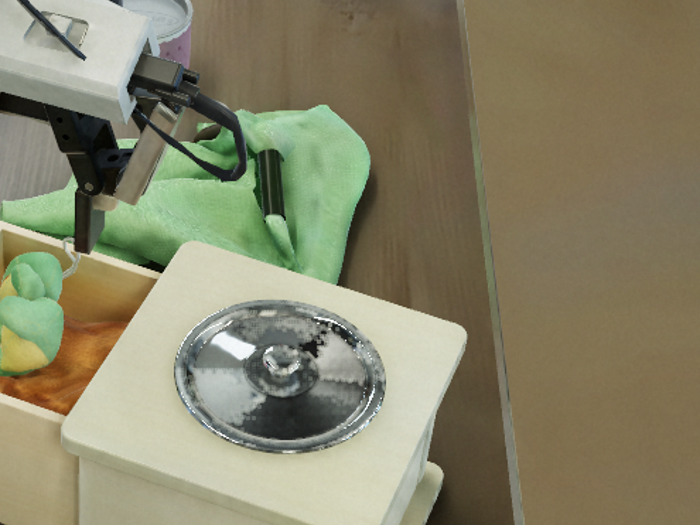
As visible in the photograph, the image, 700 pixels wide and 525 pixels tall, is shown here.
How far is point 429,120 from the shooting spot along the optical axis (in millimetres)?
1223

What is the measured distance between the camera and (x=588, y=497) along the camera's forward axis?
82.9 cm

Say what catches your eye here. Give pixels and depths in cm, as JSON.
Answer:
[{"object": "steel pot lid", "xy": [266, 379], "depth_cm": 88.0}, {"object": "green yellow plush toy", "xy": [27, 327], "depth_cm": 89.1}]

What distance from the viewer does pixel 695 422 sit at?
870 mm

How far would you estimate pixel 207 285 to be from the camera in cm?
92.9

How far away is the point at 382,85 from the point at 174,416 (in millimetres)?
439

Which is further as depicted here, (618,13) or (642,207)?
(618,13)

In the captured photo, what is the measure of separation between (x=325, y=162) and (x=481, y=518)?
262mm

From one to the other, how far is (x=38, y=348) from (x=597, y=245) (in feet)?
0.922

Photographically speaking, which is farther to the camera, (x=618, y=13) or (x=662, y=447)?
(x=618, y=13)

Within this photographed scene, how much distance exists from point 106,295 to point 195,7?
377mm

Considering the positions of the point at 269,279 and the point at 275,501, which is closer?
the point at 275,501

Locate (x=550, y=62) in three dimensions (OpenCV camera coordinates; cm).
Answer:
(11.2, -11.1, 106.5)

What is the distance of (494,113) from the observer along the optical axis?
40.34 inches

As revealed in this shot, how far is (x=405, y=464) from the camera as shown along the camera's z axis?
33.65 inches

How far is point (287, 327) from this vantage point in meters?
0.910

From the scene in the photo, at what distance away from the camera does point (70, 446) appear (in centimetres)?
84.9

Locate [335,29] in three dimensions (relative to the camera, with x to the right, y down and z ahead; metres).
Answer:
(-0.010, -0.158, 1.288)
